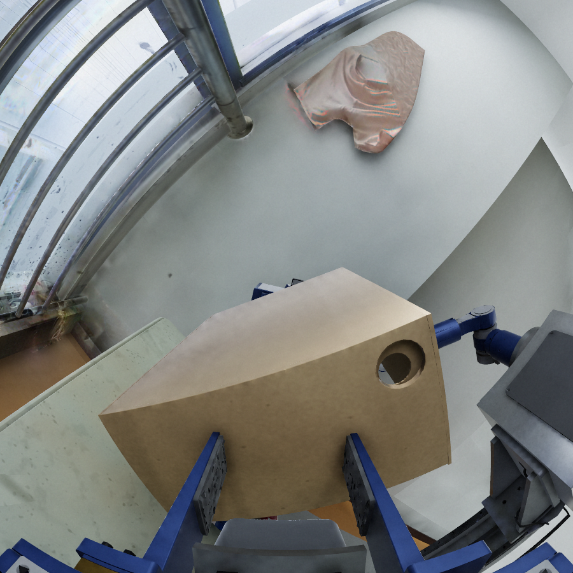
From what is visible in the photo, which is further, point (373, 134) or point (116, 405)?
point (373, 134)

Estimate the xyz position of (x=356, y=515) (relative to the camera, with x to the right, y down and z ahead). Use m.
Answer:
(0.031, 0.101, 0.094)

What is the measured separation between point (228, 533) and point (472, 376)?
176.0 cm

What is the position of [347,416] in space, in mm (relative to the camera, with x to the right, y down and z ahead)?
(31, 65, 130)

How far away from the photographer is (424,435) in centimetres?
13.2

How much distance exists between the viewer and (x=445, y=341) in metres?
0.638

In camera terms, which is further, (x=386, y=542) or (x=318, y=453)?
(x=318, y=453)

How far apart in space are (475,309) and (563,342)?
0.330 m

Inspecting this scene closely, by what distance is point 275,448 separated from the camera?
0.441 feet

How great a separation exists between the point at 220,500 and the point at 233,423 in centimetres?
7.0

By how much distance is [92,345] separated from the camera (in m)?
0.839

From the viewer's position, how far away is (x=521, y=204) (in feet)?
4.003

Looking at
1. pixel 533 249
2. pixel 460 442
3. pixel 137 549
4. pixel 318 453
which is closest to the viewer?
pixel 318 453

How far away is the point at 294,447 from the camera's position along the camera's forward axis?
13.4 cm

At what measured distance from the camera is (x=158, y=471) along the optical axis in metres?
0.141

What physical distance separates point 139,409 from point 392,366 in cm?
21.2

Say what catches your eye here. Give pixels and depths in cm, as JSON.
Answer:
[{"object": "crumpled pinkish-beige fabric", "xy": [390, 60], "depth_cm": 68.1}]

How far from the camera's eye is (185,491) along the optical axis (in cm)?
8.5
